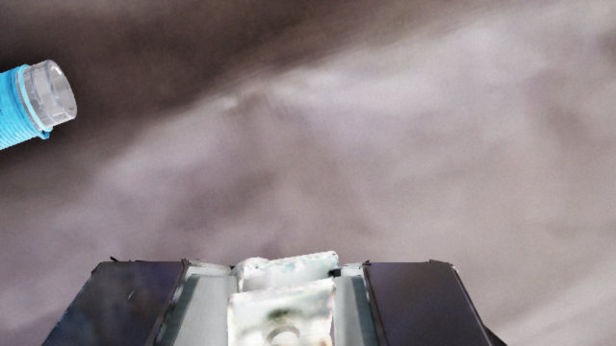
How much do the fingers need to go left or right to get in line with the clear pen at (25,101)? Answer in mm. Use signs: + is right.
-32
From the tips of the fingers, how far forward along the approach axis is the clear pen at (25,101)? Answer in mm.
6
